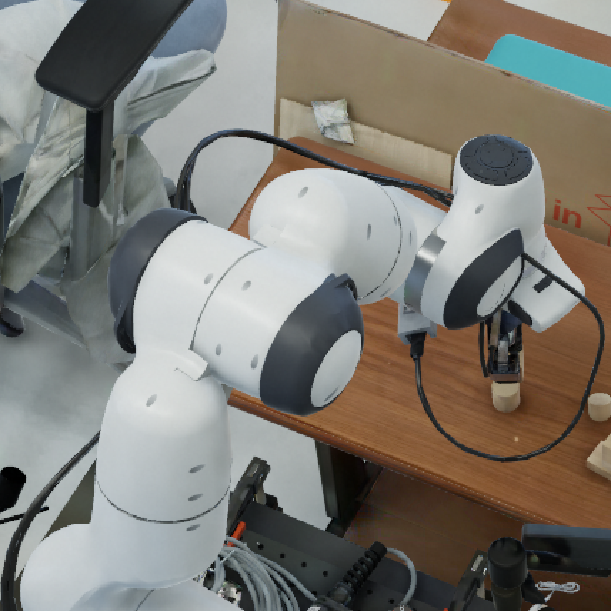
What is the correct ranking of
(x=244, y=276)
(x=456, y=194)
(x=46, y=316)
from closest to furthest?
(x=244, y=276)
(x=456, y=194)
(x=46, y=316)

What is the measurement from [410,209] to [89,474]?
57.0 centimetres

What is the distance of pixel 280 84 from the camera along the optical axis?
9.816 feet

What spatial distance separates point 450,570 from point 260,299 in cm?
146.2

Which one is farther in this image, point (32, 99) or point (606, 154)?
point (32, 99)

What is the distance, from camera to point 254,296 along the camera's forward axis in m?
2.042

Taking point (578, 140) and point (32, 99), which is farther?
point (32, 99)

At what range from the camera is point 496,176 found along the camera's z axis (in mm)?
2398

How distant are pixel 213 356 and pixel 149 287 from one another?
0.251 feet

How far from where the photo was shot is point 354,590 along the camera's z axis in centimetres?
266.5

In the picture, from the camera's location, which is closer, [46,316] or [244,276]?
[244,276]

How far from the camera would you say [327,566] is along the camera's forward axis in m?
2.707

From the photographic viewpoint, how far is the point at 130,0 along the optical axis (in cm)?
305.9

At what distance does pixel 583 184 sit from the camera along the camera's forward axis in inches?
112.58

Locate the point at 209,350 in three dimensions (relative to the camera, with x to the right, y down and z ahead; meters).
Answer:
(-0.076, 0.035, 2.057)

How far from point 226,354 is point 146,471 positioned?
0.368 ft

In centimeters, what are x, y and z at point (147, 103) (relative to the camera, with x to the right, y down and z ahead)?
(-19.9, -25.4, 330.7)

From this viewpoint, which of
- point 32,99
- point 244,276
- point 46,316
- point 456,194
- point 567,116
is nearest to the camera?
point 244,276

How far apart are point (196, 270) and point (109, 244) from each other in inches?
48.57

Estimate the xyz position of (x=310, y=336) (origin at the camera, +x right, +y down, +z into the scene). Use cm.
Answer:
(0.4, 2.4, 202.3)

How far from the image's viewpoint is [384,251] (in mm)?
2159

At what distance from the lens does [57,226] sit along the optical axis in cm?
325.7

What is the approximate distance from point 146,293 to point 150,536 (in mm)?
196
